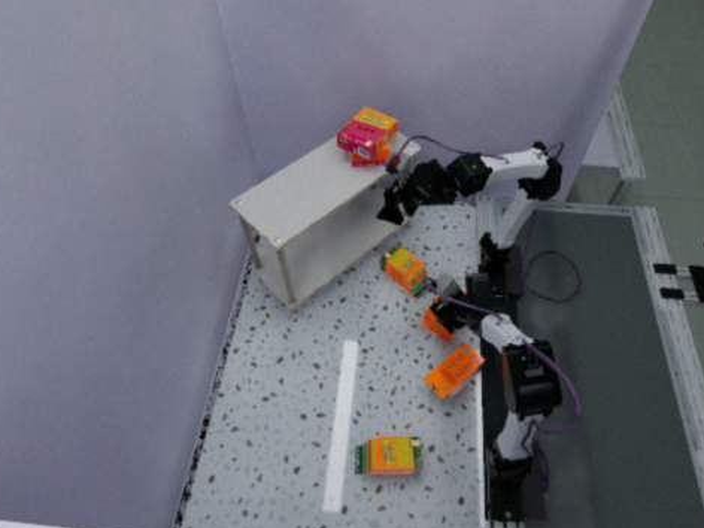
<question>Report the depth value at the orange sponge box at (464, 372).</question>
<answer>136 cm.</answer>
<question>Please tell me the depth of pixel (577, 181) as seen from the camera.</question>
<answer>Depth: 282 cm.</answer>
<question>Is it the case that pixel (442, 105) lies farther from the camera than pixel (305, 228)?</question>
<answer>Yes.</answer>
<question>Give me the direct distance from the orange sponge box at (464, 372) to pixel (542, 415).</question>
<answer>Straight line: 36 cm.</answer>
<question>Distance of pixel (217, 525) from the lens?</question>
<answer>Pixel (217, 525) sits about 125 cm away.</answer>
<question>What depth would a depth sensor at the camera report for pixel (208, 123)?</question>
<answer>It's roughly 133 cm from the lens.</answer>
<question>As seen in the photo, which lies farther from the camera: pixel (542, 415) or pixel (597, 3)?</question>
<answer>Probably pixel (597, 3).</answer>
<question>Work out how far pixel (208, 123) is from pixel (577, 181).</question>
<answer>It's about 220 cm.</answer>
